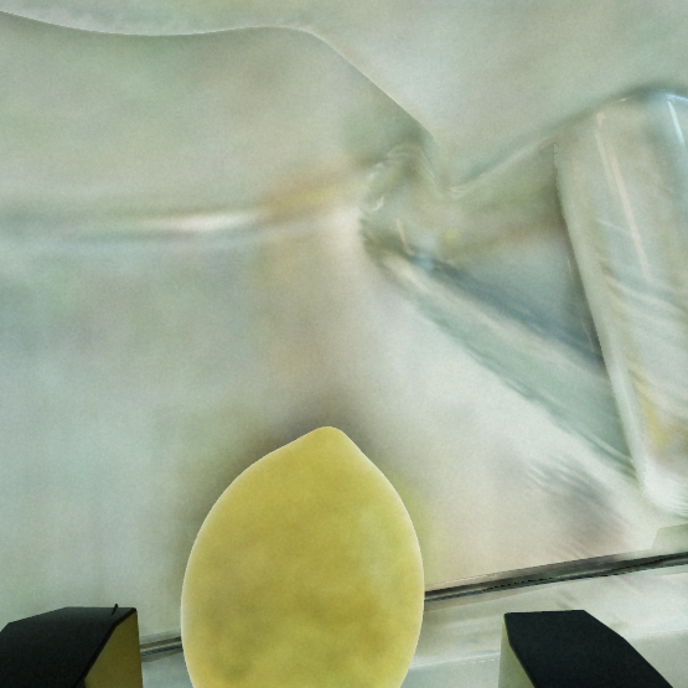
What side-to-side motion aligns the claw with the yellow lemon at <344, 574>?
0.4 cm to the right.

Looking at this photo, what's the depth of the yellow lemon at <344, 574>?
11.4 cm.

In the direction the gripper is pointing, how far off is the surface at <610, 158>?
3.4 cm.

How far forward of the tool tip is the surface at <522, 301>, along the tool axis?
5.9 cm.

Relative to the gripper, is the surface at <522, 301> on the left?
No.

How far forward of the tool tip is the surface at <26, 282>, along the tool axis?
6.0 cm.

